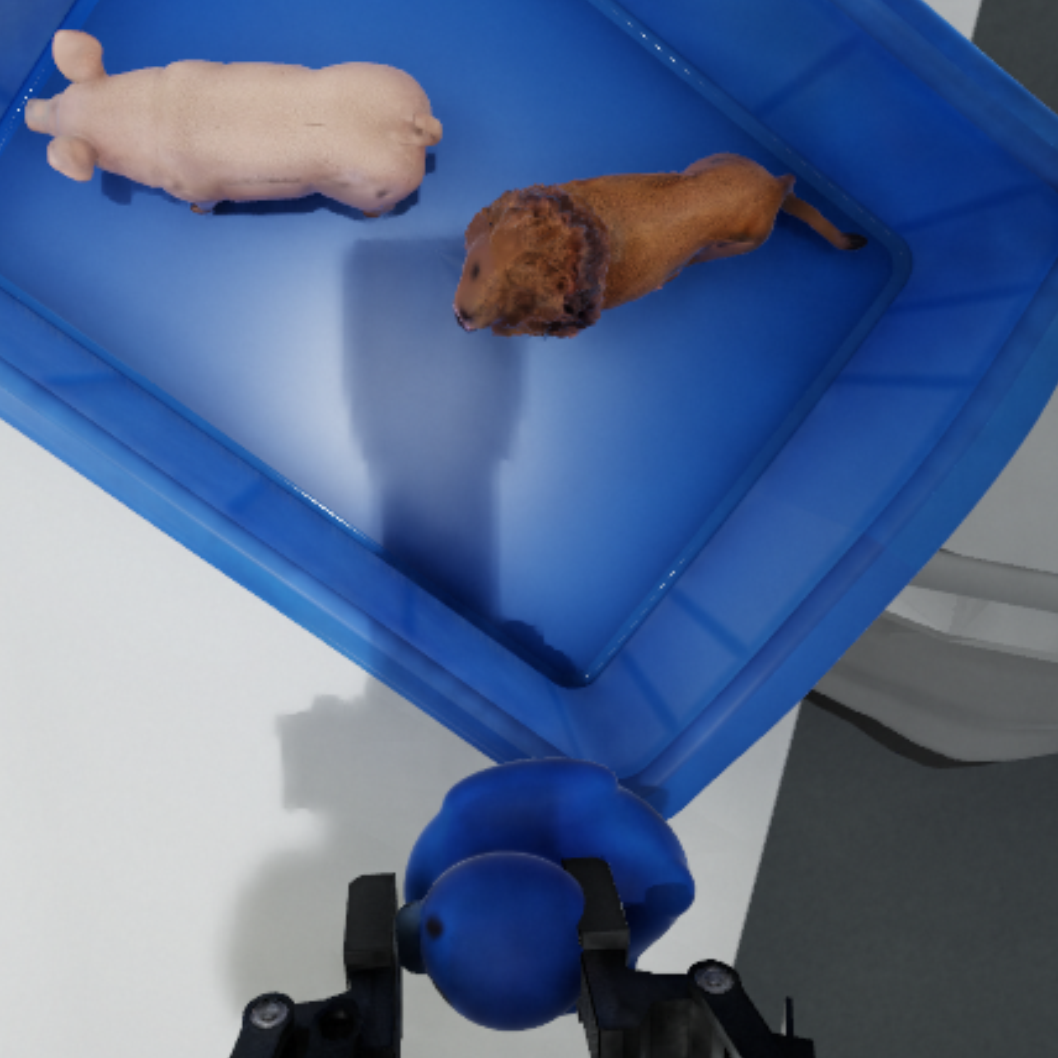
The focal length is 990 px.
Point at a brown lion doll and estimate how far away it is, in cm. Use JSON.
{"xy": [517, 278], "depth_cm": 20.3}
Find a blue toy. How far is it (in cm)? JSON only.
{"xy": [505, 861], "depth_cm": 16.0}
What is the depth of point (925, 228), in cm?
25.5
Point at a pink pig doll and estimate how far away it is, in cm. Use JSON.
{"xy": [280, 154], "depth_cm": 22.0}
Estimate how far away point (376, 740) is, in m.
0.295
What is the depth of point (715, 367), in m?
0.276
